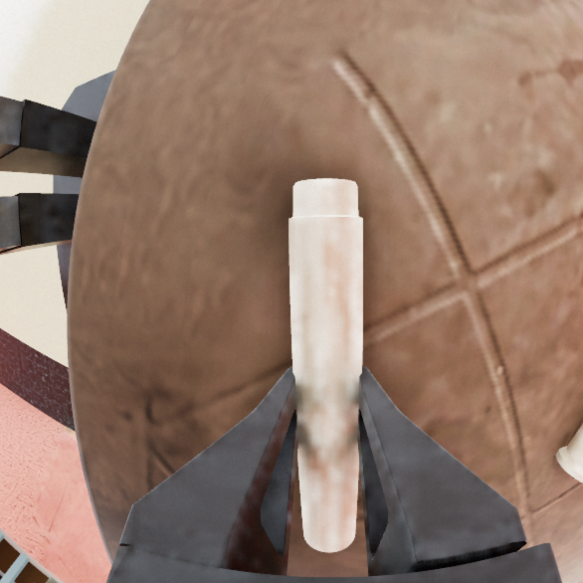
<question>What distance is the surface at (x=318, y=481) from the camera at (centimeters)? Round it. Digits only.</question>
<answer>10</answer>
<question>What's the depth of the white cylinder @ (x=333, y=361) in this frame (centimeters)? Round it. Digits only.</question>
<answer>9</answer>
<question>Which object, the surface at (x=308, y=536) or the surface at (x=239, y=438), has more distance to the camera?</question>
<answer>surface at (x=308, y=536)</answer>
<question>Quick one: depth of the surface at (x=317, y=267) (centimeters)? Round it. Digits only.</question>
<answer>9</answer>
<question>So is the surface at (x=314, y=352) further from the camera than 6 centimetres, would you say? Answer yes or no.</question>
<answer>Yes.</answer>
